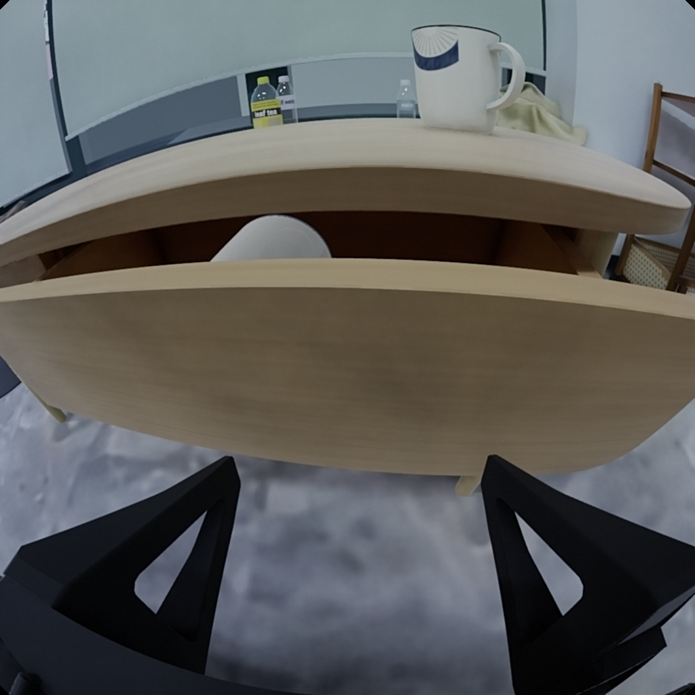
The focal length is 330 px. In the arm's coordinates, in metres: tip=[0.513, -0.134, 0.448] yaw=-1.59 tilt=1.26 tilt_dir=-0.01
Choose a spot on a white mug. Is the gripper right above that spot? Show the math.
White mug: at (440, 60)
Going straight down, the gripper lands at: (367, 596)
Gap right in the image ~ 0.071 m
Gap up in the image ~ 0.244 m
Image right, in the arm's axes = (cos(yaw), sin(yaw)) = (cos(-1.59), sin(-1.59)) = (-0.019, -1.000)
Image up, in the arm's axes = (-sin(yaw), cos(yaw)) = (1.000, -0.019)
Move = gap right * image right + gap up * image up = 0.071 * (-0.019, -1.000) + 0.244 * (1.000, -0.019) = (0.243, -0.076) m
Target = tip + move = (0.513, -0.134) + (0.243, -0.076) = (0.756, -0.210) m
Length of the move = sqrt(0.243**2 + (-0.076)**2) = 0.255 m
Lined up (within 0.02 m)? 0.255 >= 0.02, so no
